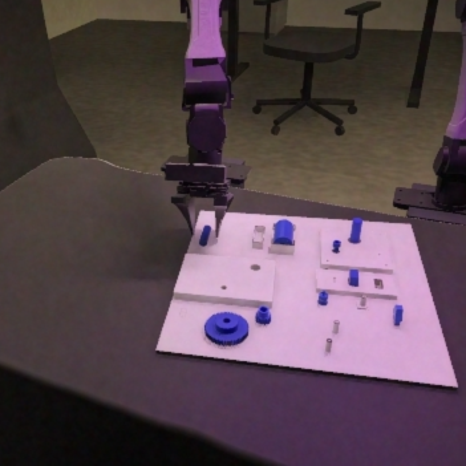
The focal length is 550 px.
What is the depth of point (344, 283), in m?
0.845
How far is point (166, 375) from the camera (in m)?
0.727
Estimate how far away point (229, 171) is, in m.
1.219
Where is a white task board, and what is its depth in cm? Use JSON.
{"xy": [306, 340], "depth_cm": 75.8}
